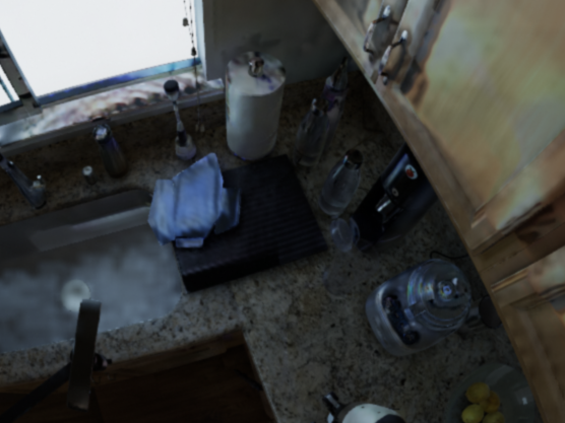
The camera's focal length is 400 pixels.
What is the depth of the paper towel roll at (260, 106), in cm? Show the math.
Actual span: about 14.7 cm
Edge pixels: (225, 106), (281, 106)
Span in the image = 281 - 225 = 56 px
Depth = focal length * actual span / span in the image = 400 * 14.7 / 56 = 105.0 cm
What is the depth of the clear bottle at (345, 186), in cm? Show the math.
Actual span: about 7.9 cm
Edge pixels: (327, 177), (355, 191)
Span in the image = sqrt((355 - 327)^2 + (191 - 177)^2) = 31 px
Depth = focal length * actual span / span in the image = 400 * 7.9 / 31 = 101.9 cm
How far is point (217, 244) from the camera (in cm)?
103.5
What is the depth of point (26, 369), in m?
0.811
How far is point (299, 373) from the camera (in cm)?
88.7
